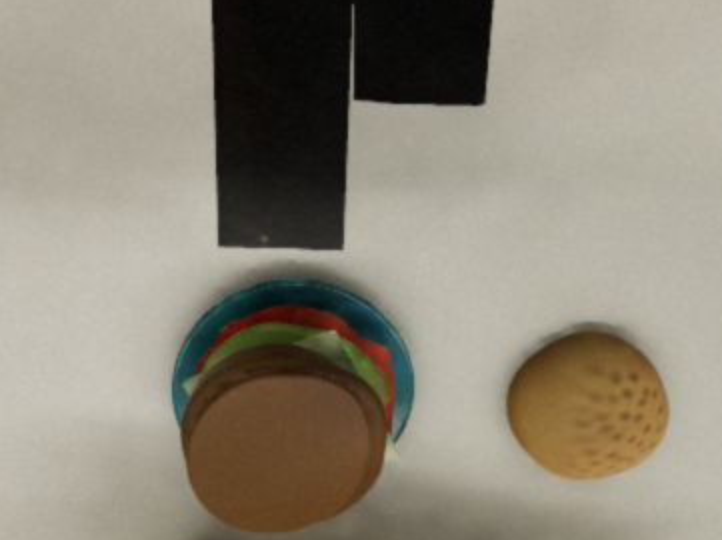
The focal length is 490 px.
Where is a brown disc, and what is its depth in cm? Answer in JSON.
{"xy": [265, 445], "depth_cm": 16.3}
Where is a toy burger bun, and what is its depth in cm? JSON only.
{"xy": [615, 397], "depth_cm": 19.4}
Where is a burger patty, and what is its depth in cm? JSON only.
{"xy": [261, 363], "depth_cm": 16.1}
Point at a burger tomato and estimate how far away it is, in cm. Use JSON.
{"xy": [385, 365], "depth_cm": 18.7}
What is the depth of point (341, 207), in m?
0.192
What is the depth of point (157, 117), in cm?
18.1
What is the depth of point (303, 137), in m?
0.185
